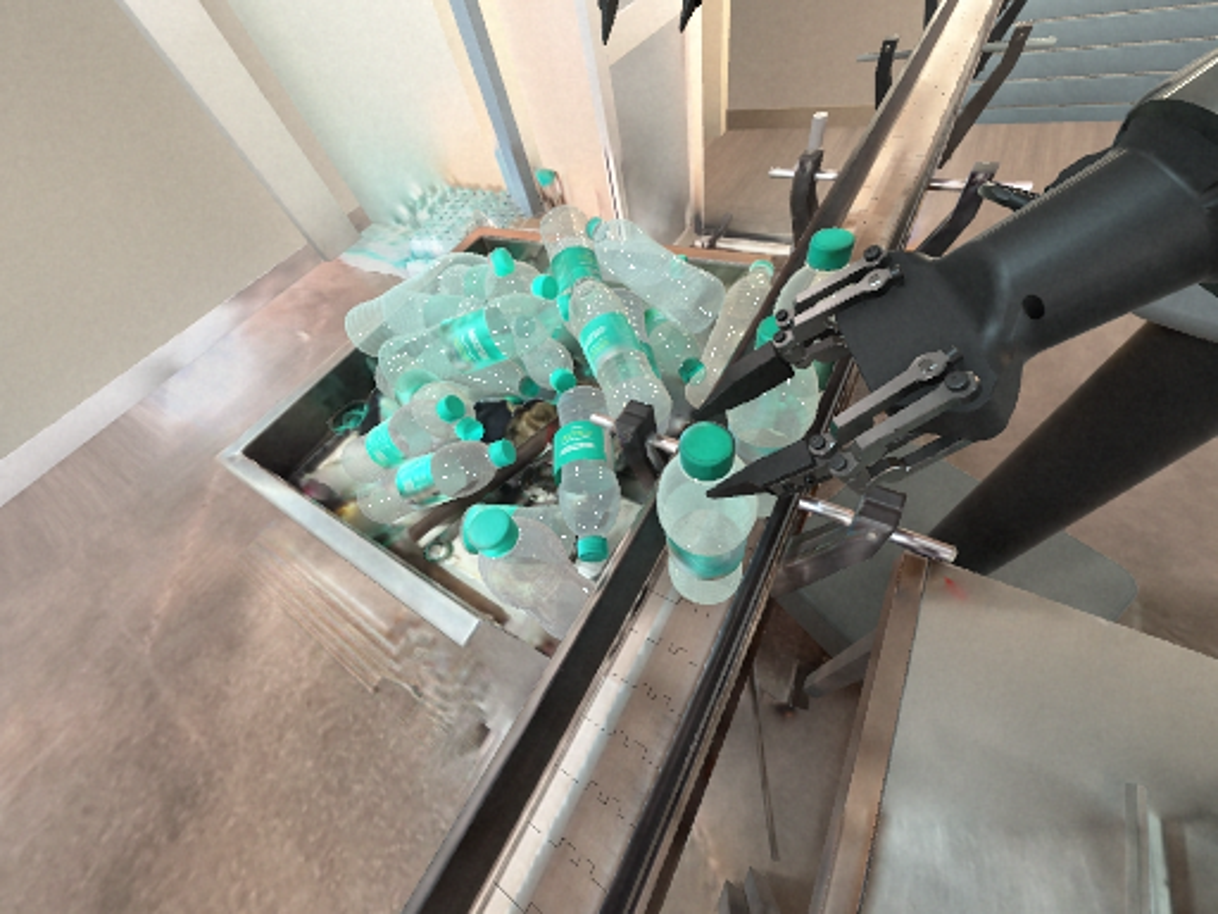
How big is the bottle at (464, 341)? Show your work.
Actual span ~ 24.3 cm
Endpoints: (381, 369), (558, 310)
Apparent span = sqrt((558 - 381)**2 + (369 - 310)**2) = 187 px
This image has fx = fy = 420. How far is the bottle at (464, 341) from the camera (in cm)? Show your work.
Distance = focal length * actual span / apparent span = 420 * 24.3 / 187 = 54.6 cm
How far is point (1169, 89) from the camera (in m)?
0.114
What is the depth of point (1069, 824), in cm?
35.4
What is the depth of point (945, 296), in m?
0.159
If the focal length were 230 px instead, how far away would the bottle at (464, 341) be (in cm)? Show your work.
Distance = focal length * actual span / apparent span = 230 * 24.3 / 187 = 29.9 cm
